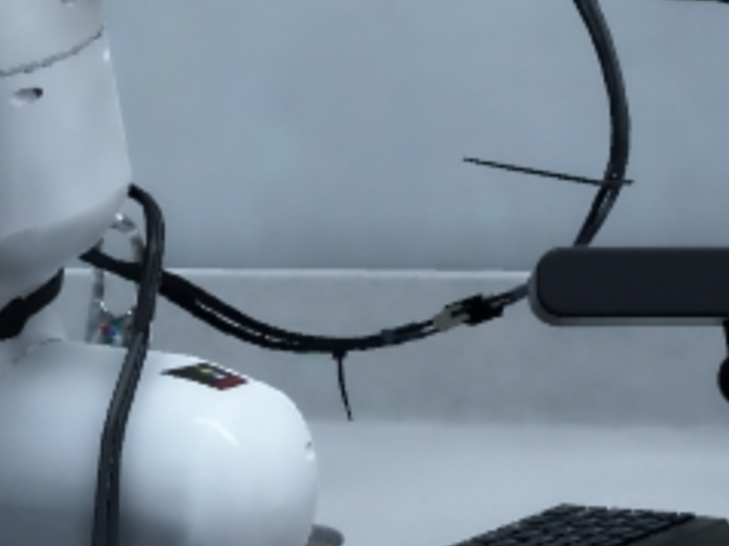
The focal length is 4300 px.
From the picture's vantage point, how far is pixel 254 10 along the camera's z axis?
108.34 inches

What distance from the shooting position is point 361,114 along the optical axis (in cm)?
274.5

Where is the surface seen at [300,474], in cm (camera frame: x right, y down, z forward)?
(-2.7, 8.4, 180.3)

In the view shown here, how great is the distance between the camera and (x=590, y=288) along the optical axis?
181.1cm

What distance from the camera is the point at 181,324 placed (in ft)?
9.224

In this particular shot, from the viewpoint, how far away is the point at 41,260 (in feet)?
5.882

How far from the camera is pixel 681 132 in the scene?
2.673 meters

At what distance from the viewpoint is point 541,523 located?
250.1cm

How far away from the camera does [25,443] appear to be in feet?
5.946

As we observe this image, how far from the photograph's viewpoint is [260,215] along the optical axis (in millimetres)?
2787
